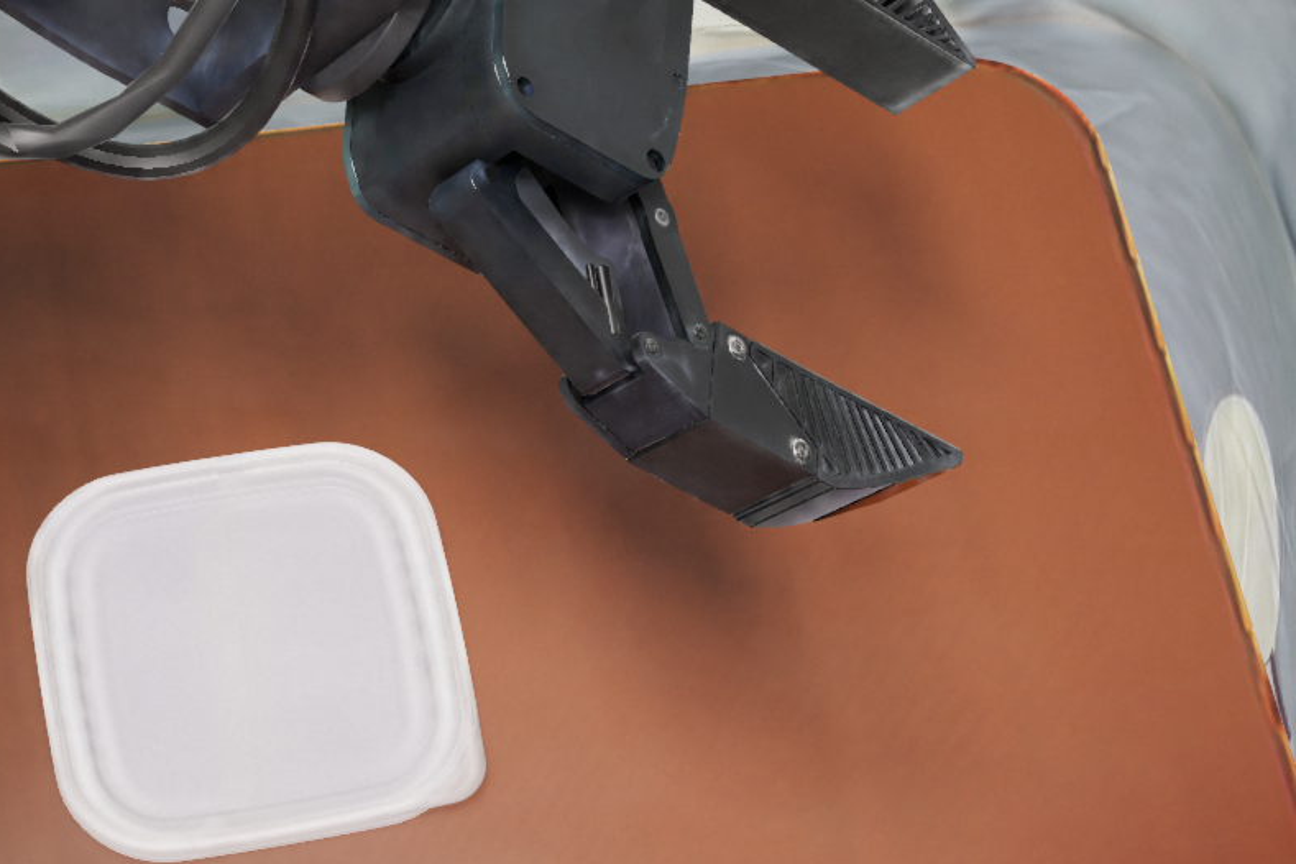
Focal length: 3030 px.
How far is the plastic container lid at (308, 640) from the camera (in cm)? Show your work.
Actual size ≈ 11.6 cm
Endpoints: (41, 685), (458, 616)
Size in the image = √((458 - 41)² + (685 - 616)²) = 423 px
Distance = focal length × actual size / size in the image = 3030 × 11.6 / 423 = 83.1 cm
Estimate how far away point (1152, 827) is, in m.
0.830
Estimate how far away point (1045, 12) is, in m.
1.028
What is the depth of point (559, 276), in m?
0.614
